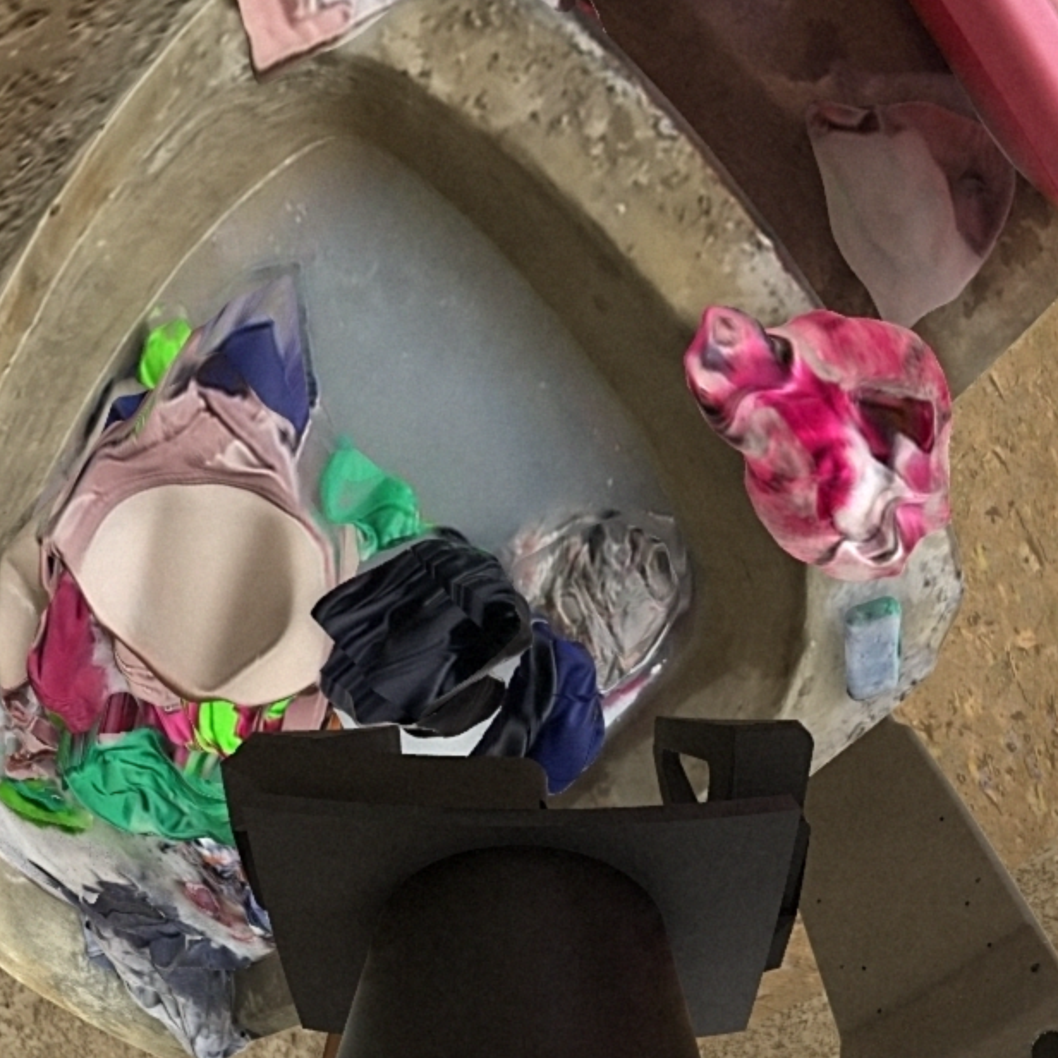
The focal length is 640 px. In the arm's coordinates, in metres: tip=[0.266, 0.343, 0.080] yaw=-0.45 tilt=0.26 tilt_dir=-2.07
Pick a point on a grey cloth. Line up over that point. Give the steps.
Grey cloth: pixel (622, 622)
Spot straight below the gripper: (534, 538)
Gap right in the image: about 0.053 m
Gap up in the image: about -0.049 m
Image right, in the arm's axes = (cos(yaw), sin(yaw)) = (cos(-0.45), sin(-0.45)) = (0.900, -0.435)
Image up, in the arm's axes = (-sin(yaw), cos(yaw)) = (0.435, 0.900)
Move = gap right * image right + gap up * image up = 0.053 * (0.900, -0.435) + (-0.049) * (0.435, 0.900) = (0.026, -0.067) m
Goal = tip + move = (0.266, 0.343) + (0.026, -0.067) = (0.292, 0.276) m
Length of the move = sqrt(0.026^2 + (-0.067)^2) = 0.072 m
Lined up to begin with (within 0.02 m)? 0.072 >= 0.02, so no
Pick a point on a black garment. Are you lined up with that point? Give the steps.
Black garment: pixel (442, 601)
Spot straight below the gripper: (534, 538)
Gap right in the image: about -0.049 m
Gap up in the image: about -0.017 m
Image right, in the arm's axes = (cos(yaw), sin(yaw)) = (cos(-0.45), sin(-0.45)) = (0.900, -0.435)
Image up, in the arm's axes = (-sin(yaw), cos(yaw)) = (0.435, 0.900)
Move = gap right * image right + gap up * image up = -0.049 * (0.900, -0.435) + (-0.017) * (0.435, 0.900) = (-0.051, 0.006) m
Goal = tip + move = (0.266, 0.343) + (-0.051, 0.006) = (0.215, 0.349) m
Length of the move = sqrt((-0.051)^2 + 0.006^2) = 0.051 m
Lined up (within 0.02 m)? 0.051 >= 0.02, so no
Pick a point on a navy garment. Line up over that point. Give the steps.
Navy garment: pixel (270, 335)
Spot straight below the gripper: (534, 538)
Gap right in the image: about -0.141 m
Gap up in the image: about 0.125 m
Image right, in the arm's axes = (cos(yaw), sin(yaw)) = (cos(-0.45), sin(-0.45)) = (0.900, -0.435)
Image up, in the arm's axes = (-sin(yaw), cos(yaw)) = (0.435, 0.900)
Move = gap right * image right + gap up * image up = -0.141 * (0.900, -0.435) + 0.125 * (0.435, 0.900) = (-0.073, 0.174) m
Goal = tip + move = (0.266, 0.343) + (-0.073, 0.174) = (0.193, 0.517) m
Length of the move = sqrt((-0.073)^2 + 0.174^2) = 0.189 m
Lined up to begin with (within 0.02 m)? 0.189 >= 0.02, so no
